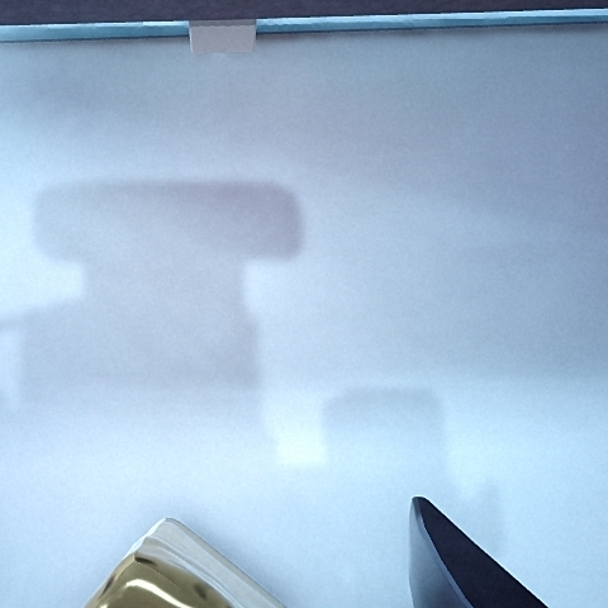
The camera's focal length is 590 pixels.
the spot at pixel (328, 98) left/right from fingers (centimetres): right: 3.7
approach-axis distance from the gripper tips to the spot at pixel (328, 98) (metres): 0.130
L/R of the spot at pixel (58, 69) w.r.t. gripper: left
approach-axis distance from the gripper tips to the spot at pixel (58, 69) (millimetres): 135
